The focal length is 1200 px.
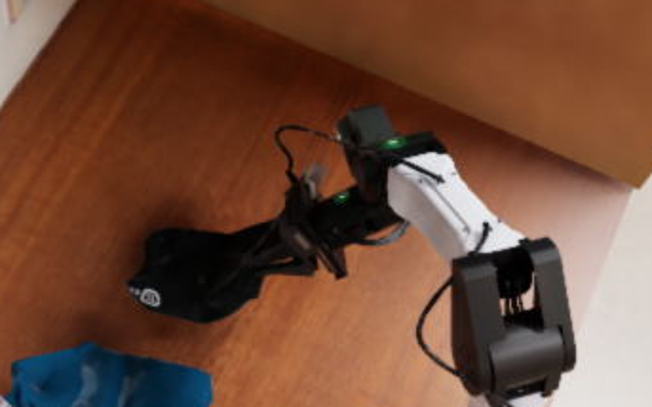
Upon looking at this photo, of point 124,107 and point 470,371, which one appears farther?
point 124,107

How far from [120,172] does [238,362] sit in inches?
11.92

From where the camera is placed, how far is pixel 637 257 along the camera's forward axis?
247.0cm

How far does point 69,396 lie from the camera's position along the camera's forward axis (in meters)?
1.338

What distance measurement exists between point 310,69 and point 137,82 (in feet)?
0.790

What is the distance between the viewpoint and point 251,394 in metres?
1.440

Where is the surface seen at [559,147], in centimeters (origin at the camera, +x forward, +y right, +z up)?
(165.1, 30.9, 7.5)

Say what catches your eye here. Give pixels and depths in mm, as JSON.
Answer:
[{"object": "black folded garment", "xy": [187, 286], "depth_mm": 1415}]

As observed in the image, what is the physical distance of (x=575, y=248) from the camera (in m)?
1.598

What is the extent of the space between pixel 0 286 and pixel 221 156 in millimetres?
337

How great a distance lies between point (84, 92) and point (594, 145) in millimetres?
678

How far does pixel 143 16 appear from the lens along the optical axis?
1.686 m

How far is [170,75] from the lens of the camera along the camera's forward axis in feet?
5.394

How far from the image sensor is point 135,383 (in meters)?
1.359

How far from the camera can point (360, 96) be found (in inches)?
65.69

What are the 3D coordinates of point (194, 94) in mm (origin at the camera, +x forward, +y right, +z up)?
(1634, -179, 149)
